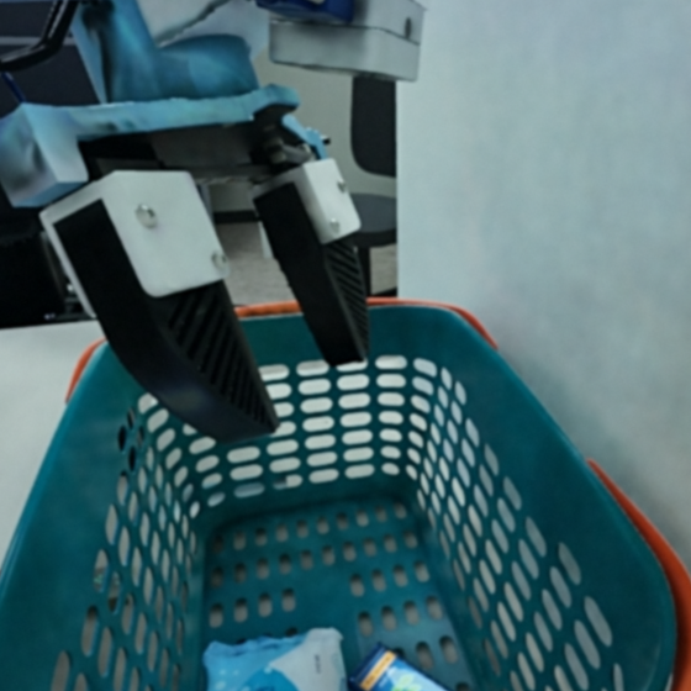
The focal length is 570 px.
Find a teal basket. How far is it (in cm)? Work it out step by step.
Position in the image: (33, 613)
Endpoints: (11, 539), (663, 539)
Span in pixels = 663 - 11 = 652 px
True span ≈ 27.4 cm
Depth = focal length · true span / span in pixels = 570 · 27.4 / 652 = 24.0 cm
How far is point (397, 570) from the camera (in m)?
0.481
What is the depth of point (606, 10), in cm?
25.8
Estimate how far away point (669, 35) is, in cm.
22.3
